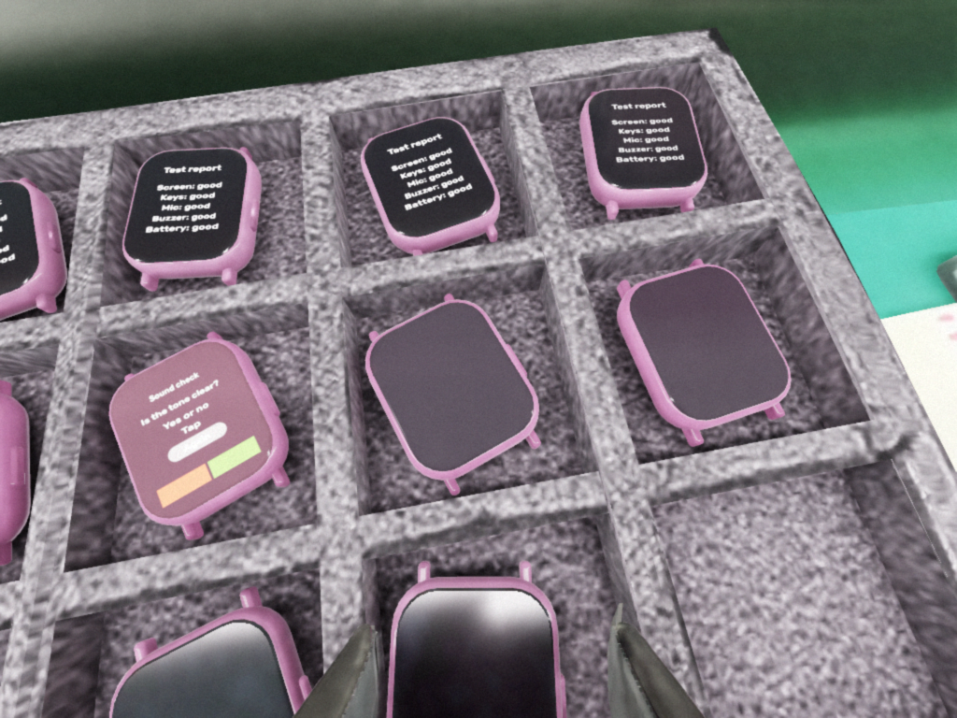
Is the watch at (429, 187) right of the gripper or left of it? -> left
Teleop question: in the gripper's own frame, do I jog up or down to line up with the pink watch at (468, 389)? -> up
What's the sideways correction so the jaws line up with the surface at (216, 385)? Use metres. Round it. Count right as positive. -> -0.08
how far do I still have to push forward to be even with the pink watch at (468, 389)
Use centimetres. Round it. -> 4
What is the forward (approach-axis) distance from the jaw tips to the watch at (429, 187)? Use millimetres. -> 86
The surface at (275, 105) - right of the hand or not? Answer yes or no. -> no
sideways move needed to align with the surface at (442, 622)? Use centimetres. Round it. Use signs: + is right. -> -1
